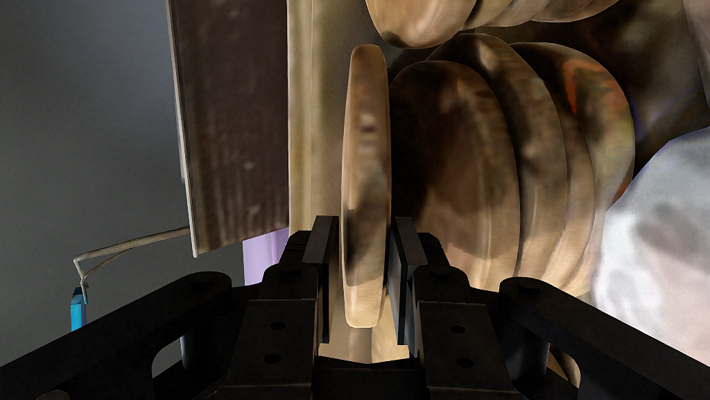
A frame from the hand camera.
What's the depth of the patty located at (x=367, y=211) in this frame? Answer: 0.142 m
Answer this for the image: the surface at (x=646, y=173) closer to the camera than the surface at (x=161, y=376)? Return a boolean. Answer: False
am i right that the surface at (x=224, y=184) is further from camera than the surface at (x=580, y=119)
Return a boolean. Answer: True
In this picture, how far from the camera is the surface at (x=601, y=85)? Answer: 0.160 m
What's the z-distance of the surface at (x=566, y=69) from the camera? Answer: 0.166 m
